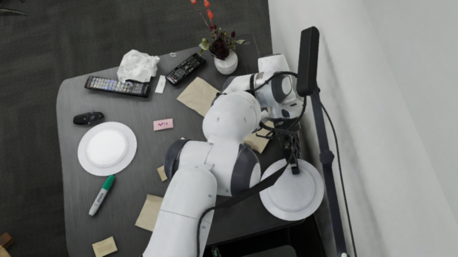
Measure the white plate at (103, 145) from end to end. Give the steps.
Real span ~ 18.8 cm
Endpoints: (77, 148), (136, 148)
Apparent span = 136 - 77 = 59 px
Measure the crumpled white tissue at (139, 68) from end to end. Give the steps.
Real span ~ 12.3 cm
Endpoints: (120, 64), (155, 73)
Apparent span = sqrt((155 - 120)**2 + (73 - 64)**2) = 36 px
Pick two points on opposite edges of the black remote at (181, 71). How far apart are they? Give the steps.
Real span ~ 14.4 cm
Endpoints: (168, 82), (202, 56)
Apparent span = sqrt((202 - 168)**2 + (82 - 56)**2) = 43 px
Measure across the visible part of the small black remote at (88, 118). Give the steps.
Real span ~ 10.2 cm
Endpoints: (73, 121), (104, 115)
Apparent span = sqrt((104 - 73)**2 + (121 - 115)**2) = 32 px
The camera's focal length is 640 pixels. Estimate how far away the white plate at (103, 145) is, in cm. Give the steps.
Distance = focal length * real span / apparent span = 640 * 18.8 / 59 = 203.9 cm
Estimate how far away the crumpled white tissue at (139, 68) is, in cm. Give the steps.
Distance = focal length * real span / apparent span = 640 * 12.3 / 36 = 218.7 cm
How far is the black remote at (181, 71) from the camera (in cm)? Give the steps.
Distance = focal length * real span / apparent span = 640 * 14.4 / 43 = 214.3 cm
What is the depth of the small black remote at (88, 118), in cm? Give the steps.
Distance = focal length * real span / apparent span = 640 * 10.2 / 32 = 204.0 cm
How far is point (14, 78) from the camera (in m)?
3.237
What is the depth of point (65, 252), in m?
2.758
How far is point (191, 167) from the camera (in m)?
1.316
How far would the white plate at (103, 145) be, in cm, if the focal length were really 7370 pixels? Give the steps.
Distance = focal length * real span / apparent span = 7370 * 18.8 / 59 = 2348.4 cm
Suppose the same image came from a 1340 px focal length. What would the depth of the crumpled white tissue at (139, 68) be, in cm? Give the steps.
Distance = focal length * real span / apparent span = 1340 * 12.3 / 36 = 457.8 cm
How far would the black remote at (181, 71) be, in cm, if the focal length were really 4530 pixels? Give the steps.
Distance = focal length * real span / apparent span = 4530 * 14.4 / 43 = 1517.0 cm
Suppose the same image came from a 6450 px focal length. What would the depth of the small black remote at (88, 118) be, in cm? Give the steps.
Distance = focal length * real span / apparent span = 6450 * 10.2 / 32 = 2055.9 cm
